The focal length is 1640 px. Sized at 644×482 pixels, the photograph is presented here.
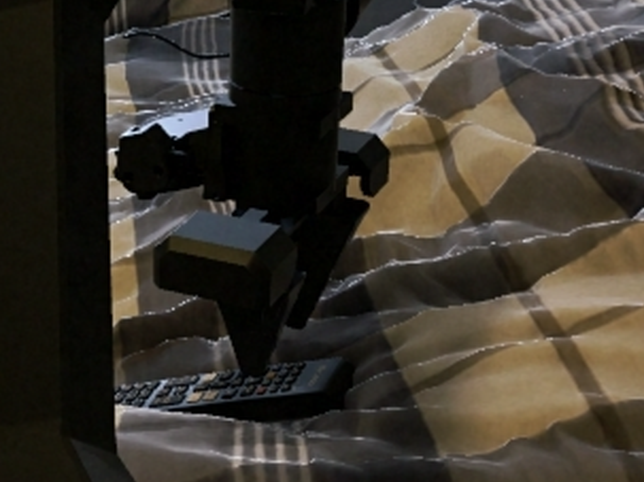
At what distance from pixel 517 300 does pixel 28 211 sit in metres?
0.441

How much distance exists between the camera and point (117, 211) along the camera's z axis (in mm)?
1212

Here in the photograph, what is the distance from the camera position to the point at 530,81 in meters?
1.144

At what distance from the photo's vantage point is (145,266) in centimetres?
110.5

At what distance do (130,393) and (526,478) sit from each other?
283 mm

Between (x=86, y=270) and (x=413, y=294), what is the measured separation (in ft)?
1.539

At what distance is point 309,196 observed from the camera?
823mm

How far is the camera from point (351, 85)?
1398mm

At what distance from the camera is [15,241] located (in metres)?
0.492

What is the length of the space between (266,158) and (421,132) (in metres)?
0.308

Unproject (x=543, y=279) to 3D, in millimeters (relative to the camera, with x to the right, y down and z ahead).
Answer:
(119, 21, 898)

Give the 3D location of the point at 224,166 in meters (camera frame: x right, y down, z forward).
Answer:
(-0.049, -0.038, 0.829)

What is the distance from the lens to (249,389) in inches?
35.11

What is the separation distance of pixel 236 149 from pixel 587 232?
0.204 m

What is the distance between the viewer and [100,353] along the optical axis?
50.0 centimetres

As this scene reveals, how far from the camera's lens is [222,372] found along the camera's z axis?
36.66 inches

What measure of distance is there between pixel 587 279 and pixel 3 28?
0.454 metres

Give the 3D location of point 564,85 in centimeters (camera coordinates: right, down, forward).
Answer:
(16.0, -10.3, 110.7)
